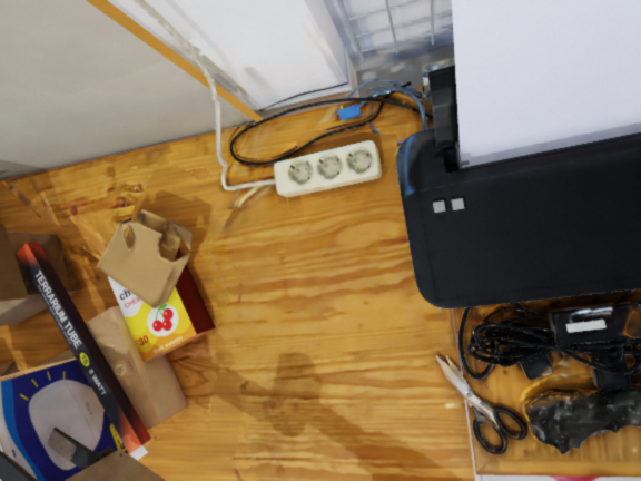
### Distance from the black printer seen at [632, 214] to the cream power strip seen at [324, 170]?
A string stretched from the cream power strip seen at [324, 170] to the black printer seen at [632, 214] would measure 15.0 inches.

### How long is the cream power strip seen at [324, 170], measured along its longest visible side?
The longest side of the cream power strip seen at [324, 170] is approximately 6.3 inches.

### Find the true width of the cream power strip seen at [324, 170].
The breadth of the cream power strip seen at [324, 170] is about 2.2 inches.

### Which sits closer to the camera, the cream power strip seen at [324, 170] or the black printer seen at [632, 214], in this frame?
Between the cream power strip seen at [324, 170] and the black printer seen at [632, 214], the lens is nearest to the black printer.

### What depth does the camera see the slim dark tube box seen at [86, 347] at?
From where the picture was taken, the slim dark tube box seen at [86, 347] is about 29.8 inches away.

